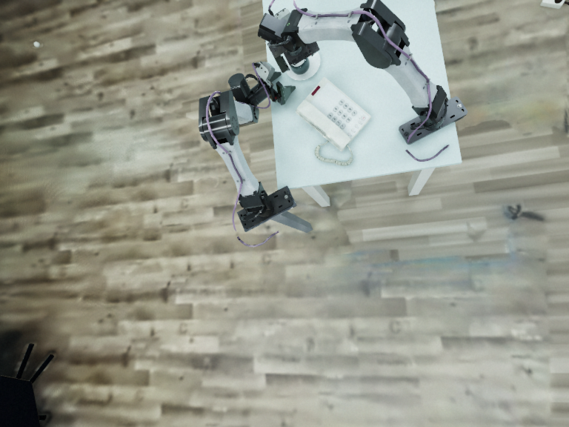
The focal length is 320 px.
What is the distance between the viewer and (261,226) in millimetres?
1957

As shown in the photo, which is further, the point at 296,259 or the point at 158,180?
the point at 158,180

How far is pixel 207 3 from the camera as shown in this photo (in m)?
2.294

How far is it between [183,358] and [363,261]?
1.244 meters

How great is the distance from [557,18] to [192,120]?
7.012 feet

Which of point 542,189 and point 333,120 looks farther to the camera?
point 542,189

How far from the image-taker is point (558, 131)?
1597 millimetres

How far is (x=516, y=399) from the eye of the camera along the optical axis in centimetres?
150.0

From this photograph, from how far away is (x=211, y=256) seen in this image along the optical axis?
2.022m

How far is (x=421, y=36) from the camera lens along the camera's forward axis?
1.096 metres

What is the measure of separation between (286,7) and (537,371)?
1.938 meters

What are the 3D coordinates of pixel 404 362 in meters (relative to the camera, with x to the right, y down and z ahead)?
(0.614, 0.757, 1.647)

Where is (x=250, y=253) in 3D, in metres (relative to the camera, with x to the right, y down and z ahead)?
(-0.209, 0.240, 1.955)

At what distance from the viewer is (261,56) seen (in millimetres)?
2116

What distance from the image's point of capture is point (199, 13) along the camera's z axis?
230.1 centimetres

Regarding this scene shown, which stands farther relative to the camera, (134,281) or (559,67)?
(134,281)

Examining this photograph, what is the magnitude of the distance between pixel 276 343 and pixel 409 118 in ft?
4.537
